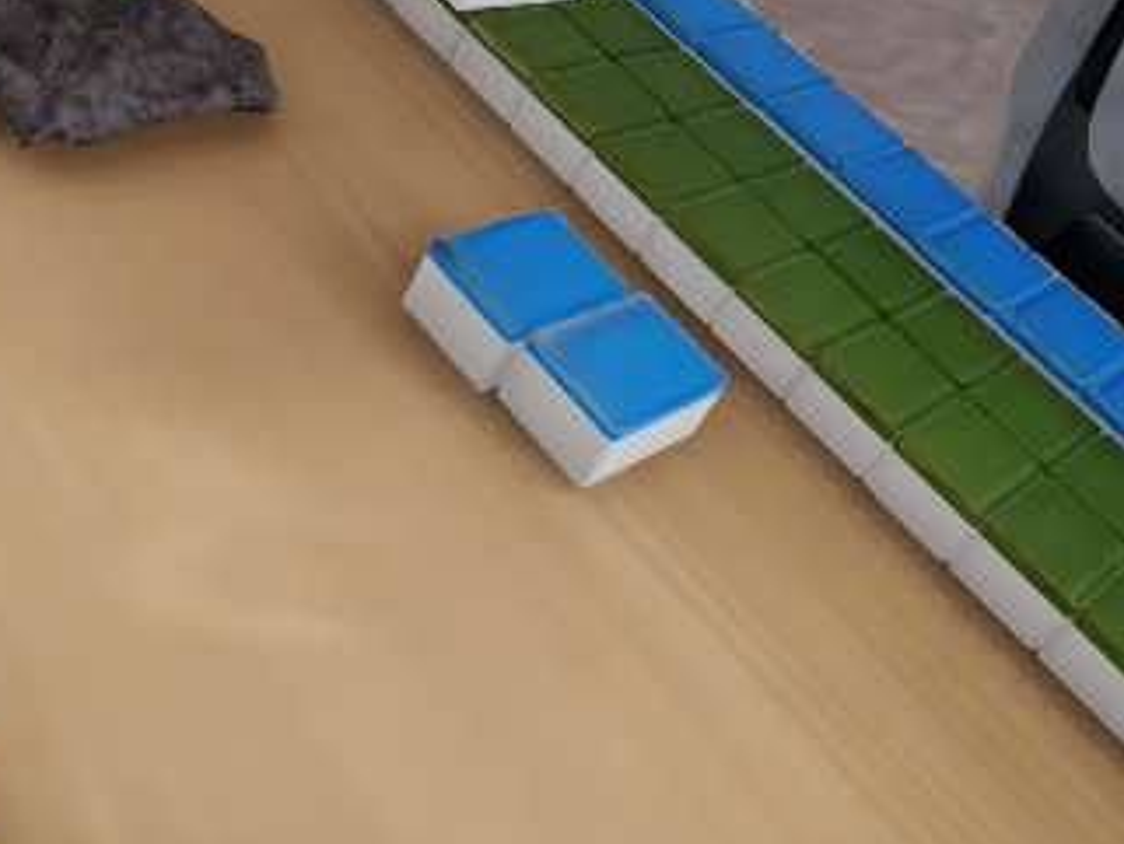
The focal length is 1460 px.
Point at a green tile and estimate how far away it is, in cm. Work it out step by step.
Location: (957, 492)
Edges: (906, 430), (990, 514)
Span in pixels = sqrt((990 - 906)**2 + (514 - 430)**2) = 119 px
Real span ~ 2.8 cm
Distance = focal length * real span / span in pixels = 1460 * 2.8 / 119 = 34.4 cm
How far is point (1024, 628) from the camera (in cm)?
34.9
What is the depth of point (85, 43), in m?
0.35
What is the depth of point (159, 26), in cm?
36.0
